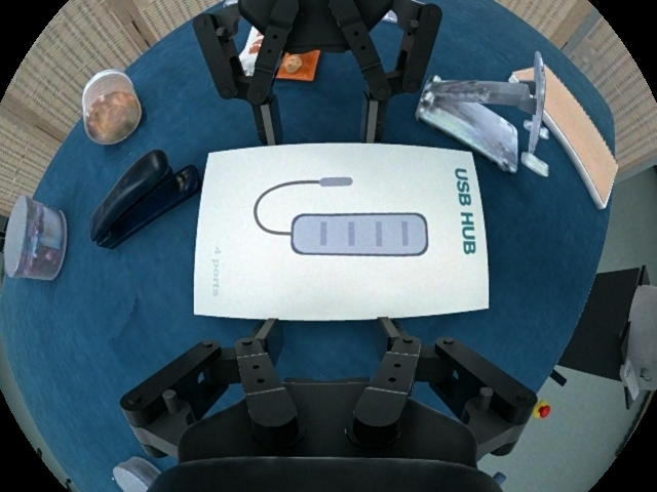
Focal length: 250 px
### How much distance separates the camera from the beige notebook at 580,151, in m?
Its depth is about 0.178 m.

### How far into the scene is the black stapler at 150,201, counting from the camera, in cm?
Around 17.6 cm.

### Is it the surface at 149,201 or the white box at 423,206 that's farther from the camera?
I'd go with the surface at 149,201.

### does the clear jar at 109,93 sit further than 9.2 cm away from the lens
Yes

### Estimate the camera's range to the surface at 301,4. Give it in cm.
About 8.2 cm from the camera.

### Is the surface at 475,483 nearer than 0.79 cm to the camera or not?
No

